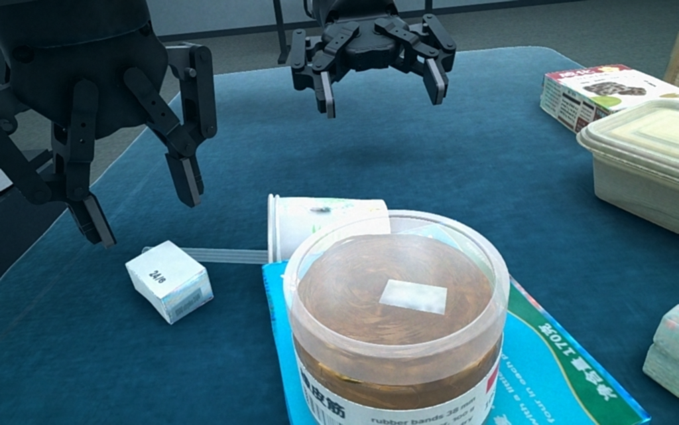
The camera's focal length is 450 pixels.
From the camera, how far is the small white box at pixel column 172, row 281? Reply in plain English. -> From where the picture was taken, the small white box at pixel column 172, row 281 is about 309 millimeters away.
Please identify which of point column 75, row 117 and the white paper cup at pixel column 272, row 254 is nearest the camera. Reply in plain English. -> Weighing point column 75, row 117 against the white paper cup at pixel column 272, row 254 for camera distance, the nearer is point column 75, row 117.
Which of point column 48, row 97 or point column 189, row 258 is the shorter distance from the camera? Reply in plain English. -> Of the two, point column 48, row 97 and point column 189, row 258, the one nearest the camera is point column 48, row 97.
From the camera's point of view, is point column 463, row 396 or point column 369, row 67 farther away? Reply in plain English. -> Comparing point column 369, row 67 with point column 463, row 396, the object at greater depth is point column 369, row 67.
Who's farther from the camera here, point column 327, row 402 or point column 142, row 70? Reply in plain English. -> Between point column 142, row 70 and point column 327, row 402, the one that lies farther from the camera is point column 142, row 70.
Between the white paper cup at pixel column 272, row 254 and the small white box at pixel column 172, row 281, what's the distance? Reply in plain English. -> The Euclidean distance from the white paper cup at pixel column 272, row 254 to the small white box at pixel column 172, row 281 measures 77 millimeters.
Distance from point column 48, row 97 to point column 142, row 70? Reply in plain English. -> Going straight from point column 142, row 70 to point column 48, row 97 covers 52 millimeters.
